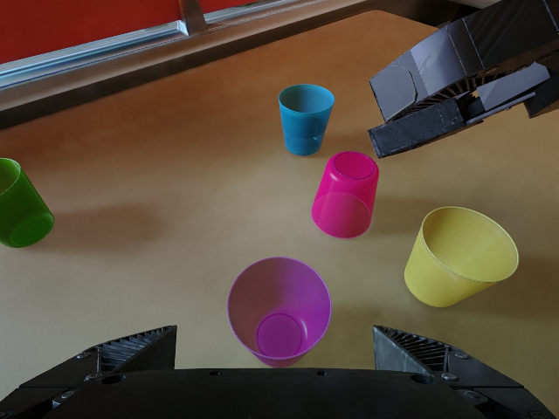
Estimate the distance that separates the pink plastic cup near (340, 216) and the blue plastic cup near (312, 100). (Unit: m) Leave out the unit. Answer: 0.208
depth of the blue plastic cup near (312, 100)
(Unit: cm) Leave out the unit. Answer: 44.1
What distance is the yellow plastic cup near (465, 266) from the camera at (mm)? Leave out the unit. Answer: 302
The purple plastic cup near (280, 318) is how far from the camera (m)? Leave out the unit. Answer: 0.291
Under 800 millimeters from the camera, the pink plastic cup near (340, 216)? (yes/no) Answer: Yes
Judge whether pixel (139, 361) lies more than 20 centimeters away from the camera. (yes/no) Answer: No
